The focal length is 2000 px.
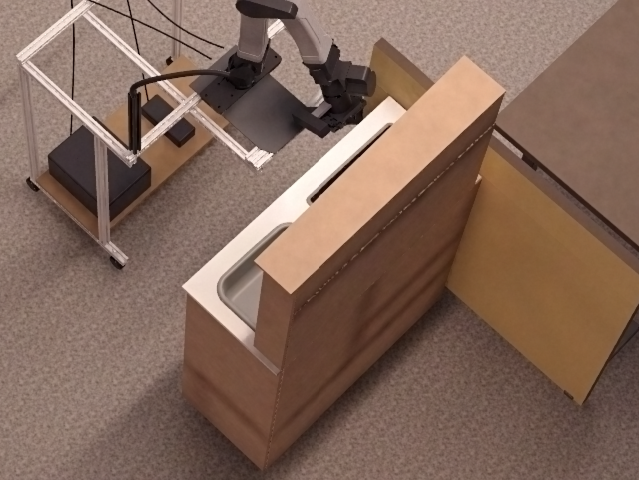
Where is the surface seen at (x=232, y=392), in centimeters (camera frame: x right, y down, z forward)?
(-19.8, 34.5, 453.4)

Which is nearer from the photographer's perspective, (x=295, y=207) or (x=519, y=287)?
(x=295, y=207)

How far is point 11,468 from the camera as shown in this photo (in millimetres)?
4748

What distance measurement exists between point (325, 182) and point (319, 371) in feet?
1.436

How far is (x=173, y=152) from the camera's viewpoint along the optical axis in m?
5.028

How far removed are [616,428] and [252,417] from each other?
0.955 meters

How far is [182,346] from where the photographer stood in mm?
4910

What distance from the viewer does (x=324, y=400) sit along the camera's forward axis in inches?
187.87

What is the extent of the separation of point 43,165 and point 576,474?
1.543m

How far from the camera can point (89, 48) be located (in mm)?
5232

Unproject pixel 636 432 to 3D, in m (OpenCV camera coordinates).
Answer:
(0.778, 0.472, 4.913)

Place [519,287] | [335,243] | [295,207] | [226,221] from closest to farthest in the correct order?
1. [335,243]
2. [295,207]
3. [519,287]
4. [226,221]

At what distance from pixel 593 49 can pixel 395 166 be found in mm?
855

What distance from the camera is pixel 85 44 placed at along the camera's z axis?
5.236 metres

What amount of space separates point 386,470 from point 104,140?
1091 mm

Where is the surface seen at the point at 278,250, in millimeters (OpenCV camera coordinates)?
(-79, 20, 3817)

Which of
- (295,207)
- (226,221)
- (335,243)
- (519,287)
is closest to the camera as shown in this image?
(335,243)

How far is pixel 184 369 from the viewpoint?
469.0 cm

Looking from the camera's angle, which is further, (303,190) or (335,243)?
(303,190)

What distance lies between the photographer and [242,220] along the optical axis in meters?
5.063

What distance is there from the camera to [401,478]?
4816 mm

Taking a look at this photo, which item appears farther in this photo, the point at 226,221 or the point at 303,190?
the point at 226,221

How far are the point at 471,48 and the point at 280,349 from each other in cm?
152.0
